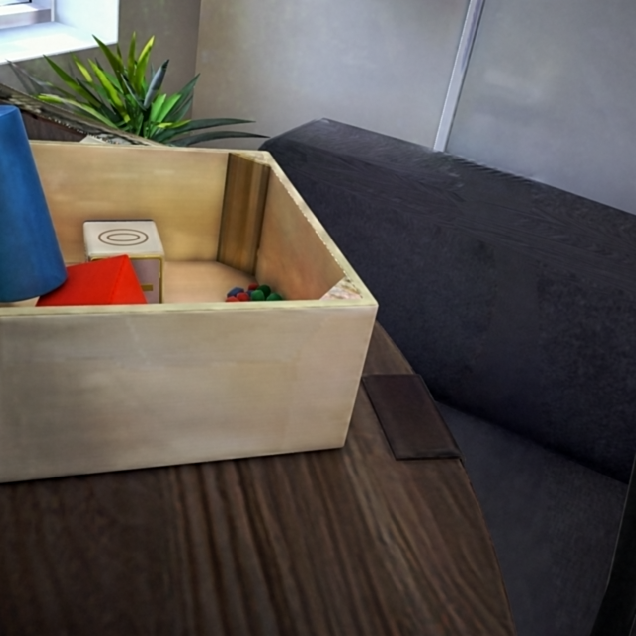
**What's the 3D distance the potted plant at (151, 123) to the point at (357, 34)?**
0.47 m.

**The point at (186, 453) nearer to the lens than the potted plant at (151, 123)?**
Yes.

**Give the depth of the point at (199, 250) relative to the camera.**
0.36 m.

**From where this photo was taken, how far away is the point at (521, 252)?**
1.28 m.

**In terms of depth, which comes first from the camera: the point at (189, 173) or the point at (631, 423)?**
The point at (189, 173).

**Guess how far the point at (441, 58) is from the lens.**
1.44 m.

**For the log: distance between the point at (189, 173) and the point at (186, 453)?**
0.14 m.

